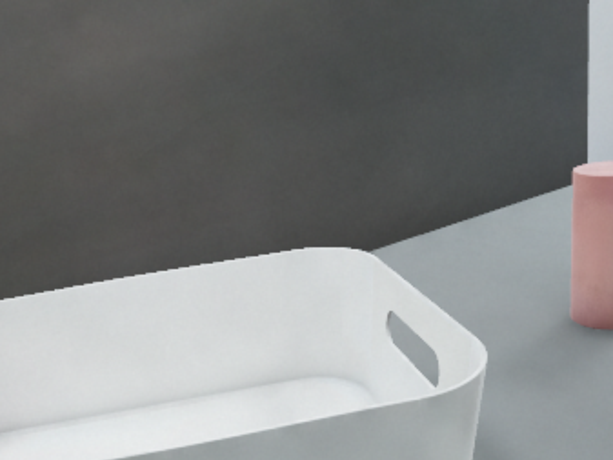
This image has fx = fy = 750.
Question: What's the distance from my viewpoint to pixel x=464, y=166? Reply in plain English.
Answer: Along the camera's viewing axis, pixel x=464, y=166 is 866 mm out.

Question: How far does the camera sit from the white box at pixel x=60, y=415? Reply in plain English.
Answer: The white box at pixel x=60, y=415 sits 456 mm from the camera.

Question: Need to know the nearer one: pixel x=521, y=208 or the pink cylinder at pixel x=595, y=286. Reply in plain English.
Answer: Of pixel x=521, y=208 and the pink cylinder at pixel x=595, y=286, nearest the camera position is the pink cylinder at pixel x=595, y=286.

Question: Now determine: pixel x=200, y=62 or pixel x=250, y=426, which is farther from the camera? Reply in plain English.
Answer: As for pixel x=200, y=62 and pixel x=250, y=426, the farther away is pixel x=200, y=62.

